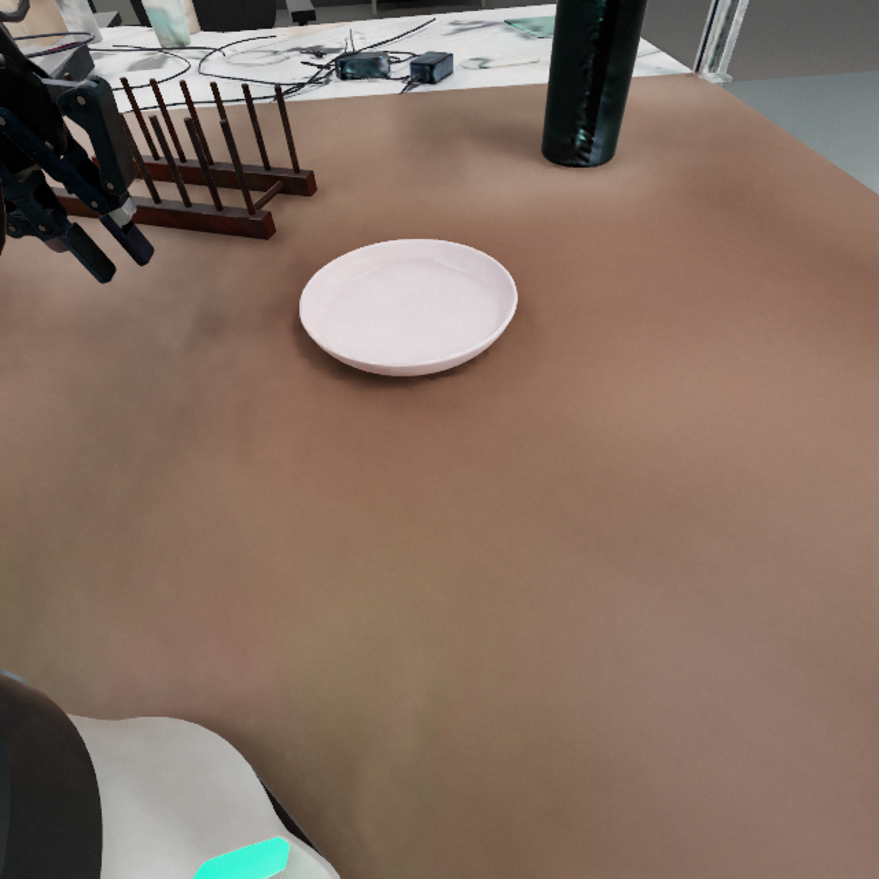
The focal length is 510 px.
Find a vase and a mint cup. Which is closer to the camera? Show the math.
Vase: pixel (580, 39), depth ≈ 54.4 cm
Mint cup: pixel (165, 28), depth ≈ 108.3 cm
Compare the depths: 54.4 < 108.3
Answer: vase
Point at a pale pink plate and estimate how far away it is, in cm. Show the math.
Pixel: (470, 301)
Edges: (299, 307), (516, 307)
Size in the image = 516 - 299 = 217 px
Real size ≈ 18.1 cm
Depth = focal length * real size / size in the image = 510 * 18.1 / 217 = 42.5 cm
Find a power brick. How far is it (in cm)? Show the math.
Pixel: (375, 63)
Edges: (335, 69), (389, 62)
Size in the image = sqrt((389 - 335)^2 + (69 - 62)^2) = 54 px
Real size ≈ 9.8 cm
Depth = focal length * real size / size in the image = 510 * 9.8 / 54 = 92.6 cm
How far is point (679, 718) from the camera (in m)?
0.240
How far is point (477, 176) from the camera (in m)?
0.636
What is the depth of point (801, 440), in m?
0.347
